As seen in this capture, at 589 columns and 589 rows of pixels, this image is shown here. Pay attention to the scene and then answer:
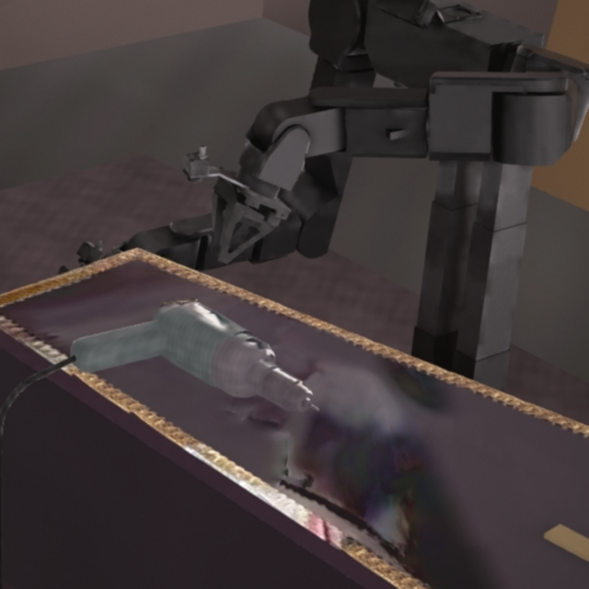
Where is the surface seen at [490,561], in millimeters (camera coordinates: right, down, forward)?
(200, 271, 1974)

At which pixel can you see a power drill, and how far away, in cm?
(220, 365), 221.5 cm

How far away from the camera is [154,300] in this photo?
2.447 m

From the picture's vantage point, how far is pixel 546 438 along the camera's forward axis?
2212 millimetres

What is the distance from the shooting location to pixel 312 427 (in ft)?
7.188

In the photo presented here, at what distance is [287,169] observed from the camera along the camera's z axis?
7.871ft

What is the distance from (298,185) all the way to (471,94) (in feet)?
2.762

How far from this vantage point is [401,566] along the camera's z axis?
195.3 centimetres

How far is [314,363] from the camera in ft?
7.648

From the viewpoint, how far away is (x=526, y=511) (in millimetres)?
2067

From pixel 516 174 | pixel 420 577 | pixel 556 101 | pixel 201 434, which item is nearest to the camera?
pixel 420 577

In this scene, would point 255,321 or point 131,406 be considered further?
point 255,321

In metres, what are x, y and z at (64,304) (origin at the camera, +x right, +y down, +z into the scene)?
(-0.286, 0.012, 2.417)

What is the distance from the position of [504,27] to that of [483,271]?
414 mm

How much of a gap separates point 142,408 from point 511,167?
0.982 meters

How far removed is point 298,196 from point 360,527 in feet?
3.989

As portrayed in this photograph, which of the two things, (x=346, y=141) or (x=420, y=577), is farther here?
(x=346, y=141)

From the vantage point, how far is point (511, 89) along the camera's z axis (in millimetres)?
2354
